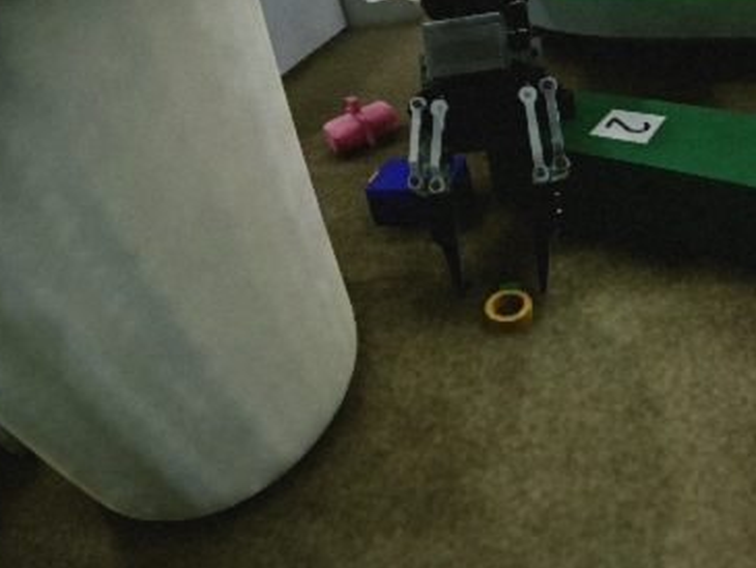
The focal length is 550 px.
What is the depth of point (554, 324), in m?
0.30
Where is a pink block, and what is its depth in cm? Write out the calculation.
Pixel: (342, 135)
Endpoints: (329, 144), (385, 102)
Apparent span = √((385 − 329)² + (144 − 102)²) = 70 px
Physical span ≈ 7.2 cm
Depth = focal length × physical span ÷ apparent span = 550 × 7.2 ÷ 70 = 56.6 cm
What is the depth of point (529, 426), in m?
0.25
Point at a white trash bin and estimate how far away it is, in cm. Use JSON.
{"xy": [98, 154], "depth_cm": 14.1}
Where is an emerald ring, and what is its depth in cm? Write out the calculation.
Pixel: (514, 293)
Endpoints: (485, 306), (531, 306)
Apparent span = 531 − 485 = 46 px
Physical span ≈ 2.7 cm
Depth = focal length × physical span ÷ apparent span = 550 × 2.7 ÷ 46 = 32.3 cm
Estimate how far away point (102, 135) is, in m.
0.14
